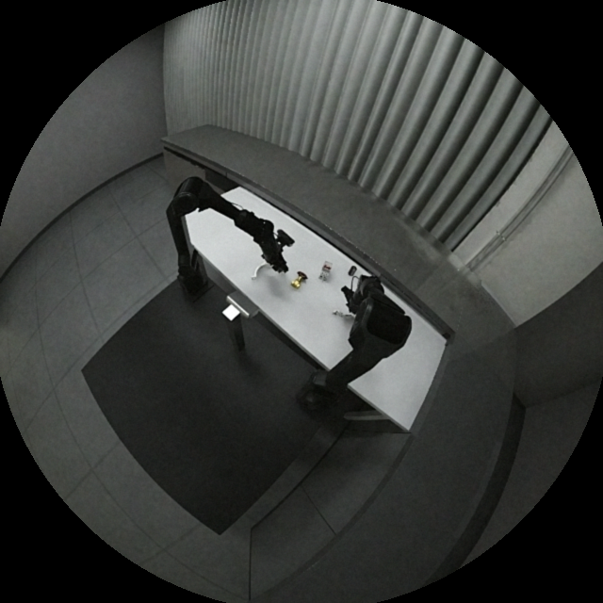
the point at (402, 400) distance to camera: 0.72 m.
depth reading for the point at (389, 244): 1.01 m.
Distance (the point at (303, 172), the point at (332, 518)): 1.82 m.
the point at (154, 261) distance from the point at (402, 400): 2.16 m.
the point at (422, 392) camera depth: 0.74 m.
